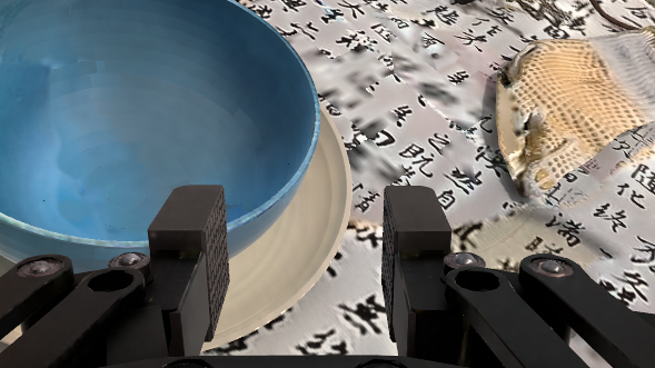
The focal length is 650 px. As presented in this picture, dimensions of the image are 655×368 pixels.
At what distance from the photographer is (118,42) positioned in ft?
1.028

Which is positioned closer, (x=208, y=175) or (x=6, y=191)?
(x=6, y=191)

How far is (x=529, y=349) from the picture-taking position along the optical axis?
0.062 metres

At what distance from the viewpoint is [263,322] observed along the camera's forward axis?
25.4 cm

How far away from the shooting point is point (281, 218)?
31.7cm

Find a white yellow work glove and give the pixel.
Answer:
(538, 98)

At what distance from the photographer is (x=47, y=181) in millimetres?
288

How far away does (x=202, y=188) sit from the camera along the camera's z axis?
0.104m

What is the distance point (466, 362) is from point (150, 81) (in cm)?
27.3

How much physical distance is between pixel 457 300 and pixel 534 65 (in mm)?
389

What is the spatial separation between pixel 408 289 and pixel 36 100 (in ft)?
0.869

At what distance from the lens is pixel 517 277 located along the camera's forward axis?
0.082 meters

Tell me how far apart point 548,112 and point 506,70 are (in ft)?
0.161

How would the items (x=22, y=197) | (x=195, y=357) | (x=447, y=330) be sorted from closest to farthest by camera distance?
(x=195, y=357)
(x=447, y=330)
(x=22, y=197)

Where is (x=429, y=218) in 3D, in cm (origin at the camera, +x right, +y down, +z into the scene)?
(1.5, 0.5, 9.3)

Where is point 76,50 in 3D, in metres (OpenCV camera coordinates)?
(-0.118, -0.063, 0.306)

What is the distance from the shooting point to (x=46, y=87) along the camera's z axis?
30.0 cm

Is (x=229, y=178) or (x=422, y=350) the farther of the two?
(x=229, y=178)
